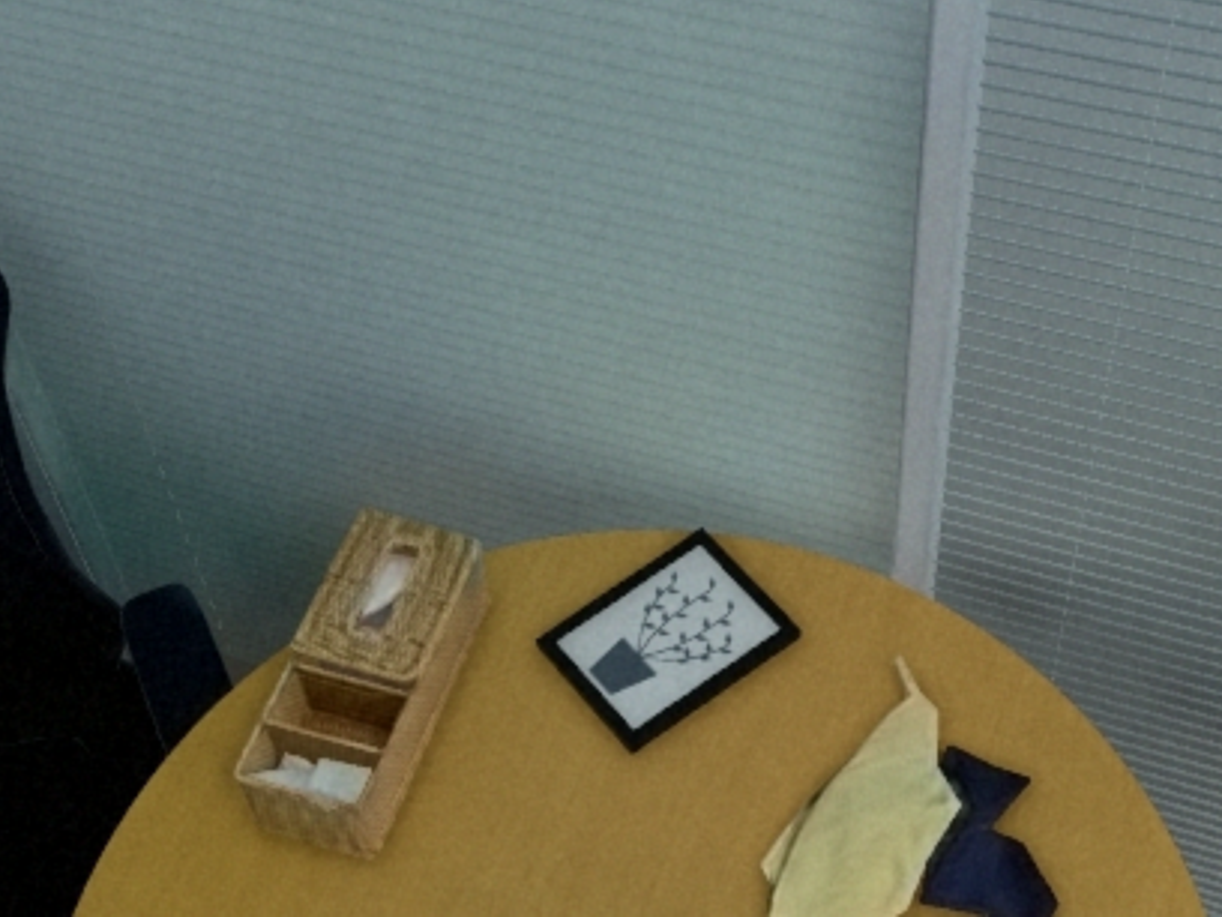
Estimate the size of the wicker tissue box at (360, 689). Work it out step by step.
Actual size ≈ 31.9 cm
Edge pixels: (294, 838), (434, 526)
Size in pixels = sqrt((434 - 294)^2 + (838 - 526)^2) = 342 px
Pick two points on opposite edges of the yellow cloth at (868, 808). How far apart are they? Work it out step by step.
Actual size ≈ 11.4 cm
Edge pixels: (827, 781), (932, 851)
Size in pixels = sqrt((932 - 827)^2 + (851 - 781)^2) = 126 px
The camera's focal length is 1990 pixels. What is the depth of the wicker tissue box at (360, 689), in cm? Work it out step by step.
Depth = focal length * actual size / size in pixels = 1990 * 31.9 / 342 = 185.6 cm
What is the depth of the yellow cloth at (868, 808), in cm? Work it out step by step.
Depth = focal length * actual size / size in pixels = 1990 * 11.4 / 126 = 180.0 cm
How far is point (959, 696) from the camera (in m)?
1.88
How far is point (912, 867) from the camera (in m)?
1.74
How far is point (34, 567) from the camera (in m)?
2.29
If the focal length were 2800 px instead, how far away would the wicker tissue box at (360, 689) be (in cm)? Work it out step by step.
Depth = focal length * actual size / size in pixels = 2800 * 31.9 / 342 = 261.2 cm
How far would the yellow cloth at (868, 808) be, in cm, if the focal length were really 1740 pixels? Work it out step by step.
Depth = focal length * actual size / size in pixels = 1740 * 11.4 / 126 = 157.4 cm
